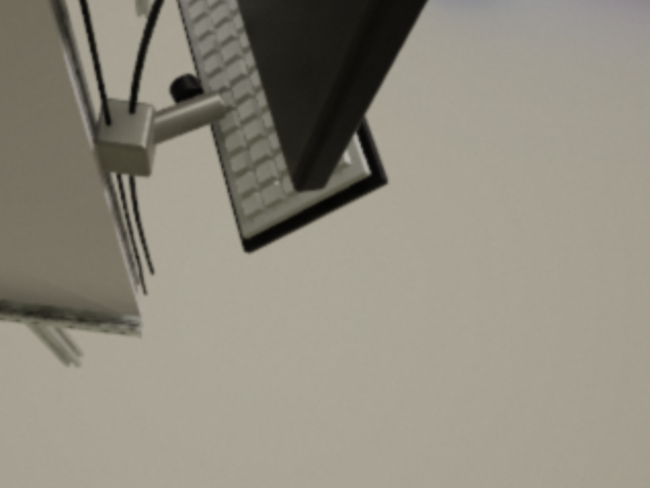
farther from camera (the spot at x=357, y=175 vs the spot at x=74, y=296): spot at x=74, y=296
farther from camera (the spot at x=13, y=115 vs the spot at x=304, y=21): spot at x=13, y=115
farther from camera (the spot at x=140, y=122 vs the spot at x=25, y=25): spot at x=140, y=122
the spot at x=25, y=25 → the spot at x=357, y=175 length (mm): 213
the spot at x=126, y=329 depth value (mm): 735
true distance the spot at x=140, y=122 to the spot at x=304, y=21 (mm): 249
distance the spot at x=74, y=296 to the spot at x=126, y=329 (mm): 75
